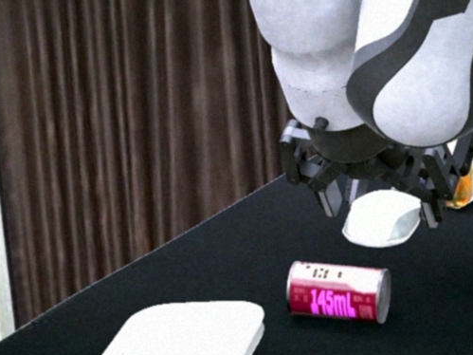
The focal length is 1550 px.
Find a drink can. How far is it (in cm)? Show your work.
Position in the image: (333, 285)
Edge pixels: (287, 287), (390, 296)
Size in pixels = √((390 - 287)² + (296 - 287)²) = 103 px
True size ≈ 10.1 cm
Depth = focal length · true size / size in pixels = 1550 · 10.1 / 103 = 152.0 cm
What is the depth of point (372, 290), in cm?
141.8
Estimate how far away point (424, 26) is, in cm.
99.2
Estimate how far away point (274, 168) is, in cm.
226.2
